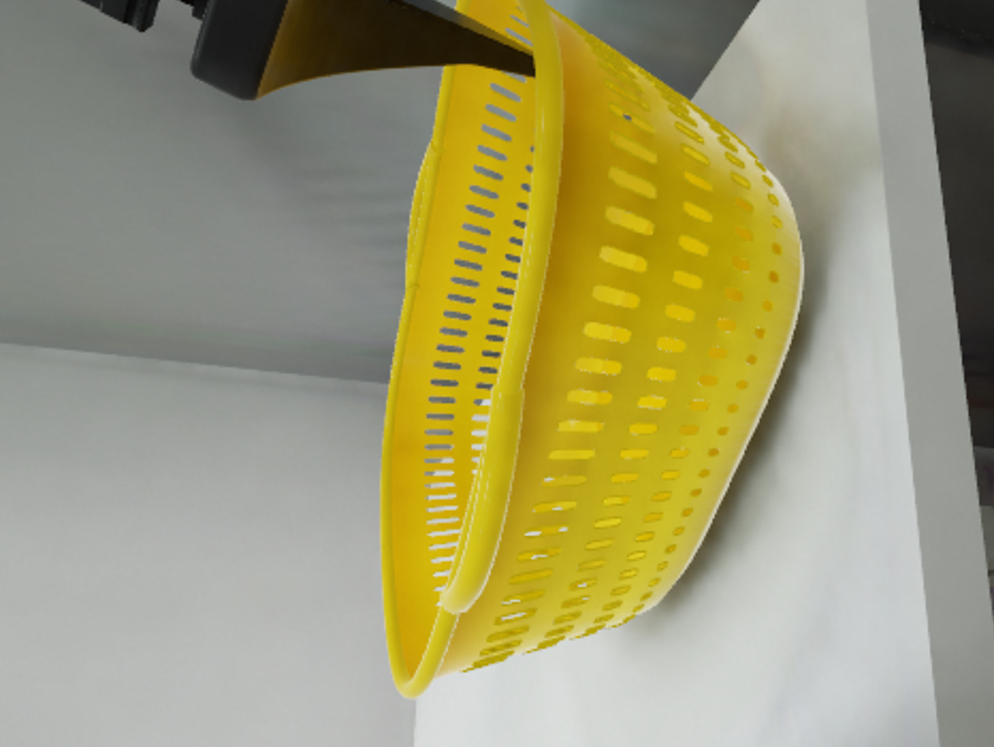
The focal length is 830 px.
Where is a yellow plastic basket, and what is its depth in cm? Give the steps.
Location: (645, 464)
Opposite edges: (557, 641), (630, 60)
Apparent size = √((630 − 557)² + (641 − 60)²) = 586 px
Physical size ≈ 14.9 cm
Distance = focal length × physical size ÷ apparent size = 830 × 14.9 ÷ 586 = 21.1 cm
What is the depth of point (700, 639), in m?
0.251
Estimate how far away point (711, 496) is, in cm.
22.9
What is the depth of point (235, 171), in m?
0.456
